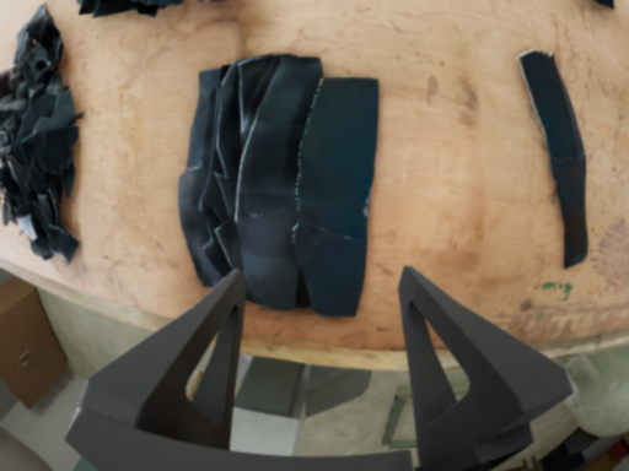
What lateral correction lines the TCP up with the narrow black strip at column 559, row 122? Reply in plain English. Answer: 20.0cm to the right, more or less.
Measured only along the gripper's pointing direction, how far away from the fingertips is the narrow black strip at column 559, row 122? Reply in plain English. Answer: Still 9.8cm.
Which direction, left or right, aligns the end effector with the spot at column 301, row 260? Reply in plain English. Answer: Left.
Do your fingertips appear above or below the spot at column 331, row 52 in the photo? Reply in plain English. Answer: In the photo, the fingertips are below the spot at column 331, row 52.
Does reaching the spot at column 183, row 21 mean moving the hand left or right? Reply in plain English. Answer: Left, no doubt.
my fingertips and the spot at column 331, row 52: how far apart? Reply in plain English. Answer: I estimate 16.3cm.
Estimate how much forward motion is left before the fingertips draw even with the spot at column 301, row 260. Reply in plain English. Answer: 8.2cm ahead.
